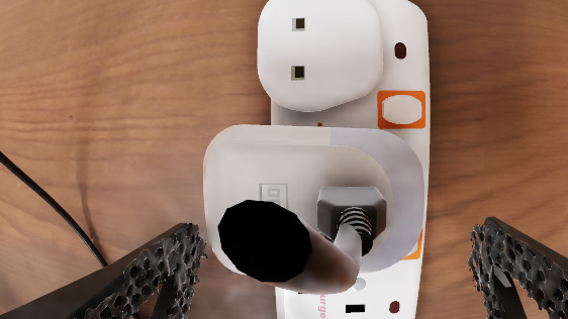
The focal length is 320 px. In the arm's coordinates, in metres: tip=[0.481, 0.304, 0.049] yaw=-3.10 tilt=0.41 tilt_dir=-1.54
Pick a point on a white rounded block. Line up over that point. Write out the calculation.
White rounded block: at (316, 38)
Spot straight below the gripper: (336, 217)
Gap right in the picture: about -0.006 m
Gap up in the picture: about 0.069 m
Picture right, in the arm's axes = (cos(yaw), sin(yaw)) = (cos(-3.10), sin(-3.10)) = (-0.999, -0.042)
Picture up, in the arm's axes = (-sin(yaw), cos(yaw)) = (0.042, -0.999)
Move = gap right * picture right + gap up * picture up = -0.006 * (-0.999, -0.042) + 0.069 * (0.042, -0.999) = (0.009, -0.069) m
Target = tip + move = (0.481, 0.304) + (0.009, -0.069) = (0.490, 0.235) m
Length of the move = sqrt(0.009^2 + (-0.069)^2) = 0.070 m
Lined up to begin with (within 0.02 m)? 0.070 >= 0.02, so no
